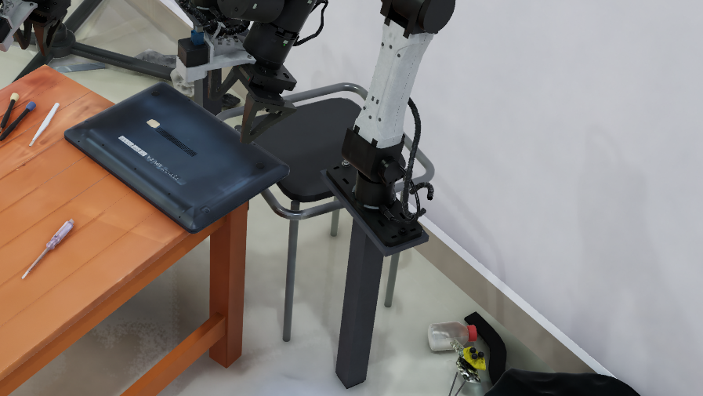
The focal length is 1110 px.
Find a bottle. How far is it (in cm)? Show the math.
Position in the image: (462, 332)
Edge pixels: (428, 337), (477, 333)
Size in the image = √((477 − 428)² + (337 − 333)²) = 49 px
Real size ≈ 9.6 cm
Distance from the camera = focal length × real size ÷ size in the image = 1110 × 9.6 ÷ 49 = 217.5 cm
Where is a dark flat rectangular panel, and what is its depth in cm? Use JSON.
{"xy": [140, 194], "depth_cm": 176.5}
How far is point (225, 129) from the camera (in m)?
1.881
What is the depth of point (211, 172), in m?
1.795
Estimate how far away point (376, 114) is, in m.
1.645
